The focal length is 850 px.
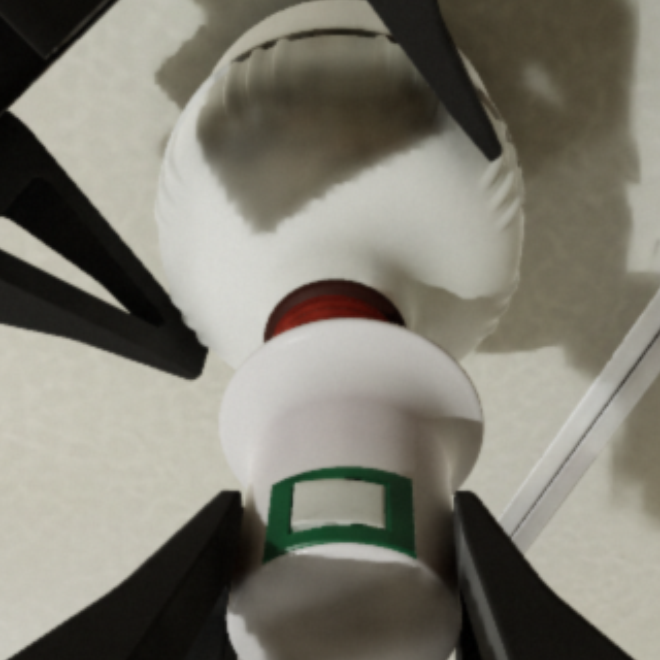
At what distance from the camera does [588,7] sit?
0.893ft

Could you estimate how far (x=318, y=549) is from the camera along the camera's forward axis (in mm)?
107

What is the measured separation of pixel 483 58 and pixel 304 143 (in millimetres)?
121

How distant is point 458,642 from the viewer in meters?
0.117

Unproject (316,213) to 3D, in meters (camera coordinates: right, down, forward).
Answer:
(-0.002, -0.025, 0.185)

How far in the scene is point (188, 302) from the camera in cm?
21.2

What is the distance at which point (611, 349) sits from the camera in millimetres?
337

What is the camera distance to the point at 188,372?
215mm

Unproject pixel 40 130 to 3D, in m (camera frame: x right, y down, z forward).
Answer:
(-0.098, -0.067, 0.302)

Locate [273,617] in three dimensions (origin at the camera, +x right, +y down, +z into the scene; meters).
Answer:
(-0.007, 0.039, 0.113)

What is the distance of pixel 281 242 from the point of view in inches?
7.32

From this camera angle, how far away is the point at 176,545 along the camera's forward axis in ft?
0.352

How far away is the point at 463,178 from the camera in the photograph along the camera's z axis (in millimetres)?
192
